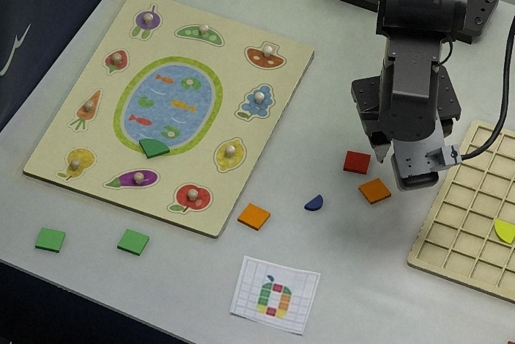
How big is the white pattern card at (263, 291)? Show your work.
True size ≈ 8.1 cm
Endpoints: (236, 284), (311, 304)
Size in pixels = √((311 − 236)² + (304 − 284)²) = 78 px
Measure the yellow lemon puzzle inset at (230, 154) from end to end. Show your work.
True size ≈ 3.8 cm
Endpoints: (214, 161), (245, 148)
Size in pixels = √((245 − 214)² + (161 − 148)²) = 34 px
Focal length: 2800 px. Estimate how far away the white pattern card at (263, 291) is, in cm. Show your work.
Distance = focal length × true size / size in pixels = 2800 × 8.1 / 78 = 290.8 cm
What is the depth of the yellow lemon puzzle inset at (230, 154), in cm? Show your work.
Distance = focal length × true size / size in pixels = 2800 × 3.8 / 34 = 312.9 cm
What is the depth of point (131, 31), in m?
3.148
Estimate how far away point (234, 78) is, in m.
3.099
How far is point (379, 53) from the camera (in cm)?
313.7
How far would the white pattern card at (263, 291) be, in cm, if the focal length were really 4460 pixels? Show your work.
Distance = focal length × true size / size in pixels = 4460 × 8.1 / 78 = 463.2 cm
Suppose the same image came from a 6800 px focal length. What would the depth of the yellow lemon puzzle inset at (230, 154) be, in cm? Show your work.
Distance = focal length × true size / size in pixels = 6800 × 3.8 / 34 = 760.0 cm
